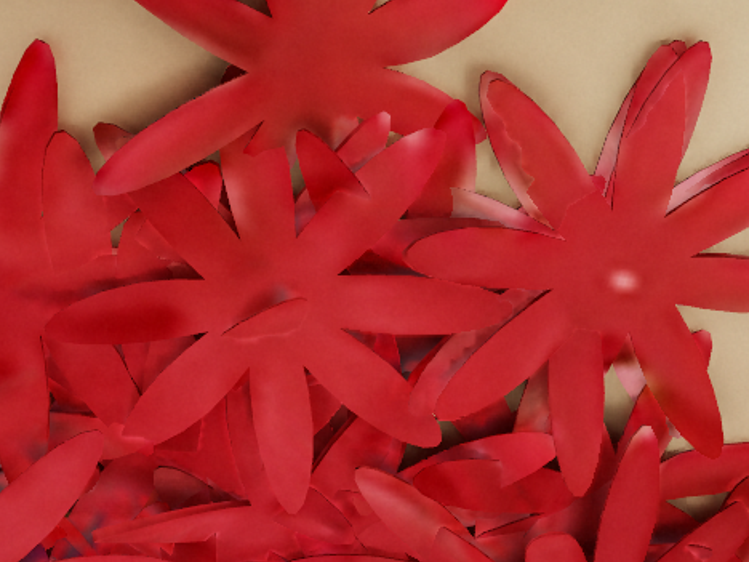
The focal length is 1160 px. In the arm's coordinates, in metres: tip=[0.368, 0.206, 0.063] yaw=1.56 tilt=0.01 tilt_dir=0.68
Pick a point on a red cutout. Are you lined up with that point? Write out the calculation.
Red cutout: pixel (322, 55)
Where the gripper would land: (301, 32)
Offset right in the picture: about 0.003 m
Offset up in the picture: about -0.004 m
Picture right, in the arm's axes = (cos(yaw), sin(yaw)) = (cos(1.56), sin(1.56)) = (0.011, 1.000)
Picture up, in the arm's axes = (-sin(yaw), cos(yaw)) = (-1.000, 0.011)
Move = offset right * picture right + offset up * picture up = 0.003 * (0.011, 1.000) + (-0.004) * (-1.000, 0.011) = (0.004, 0.003) m
New position = tip + move = (0.368, 0.206) + (0.004, 0.003) = (0.372, 0.209) m
Distance to move = sqrt(0.004^2 + 0.003^2) = 0.005 m
Lined up (within 0.02 m)? 0.005 < 0.02, so yes
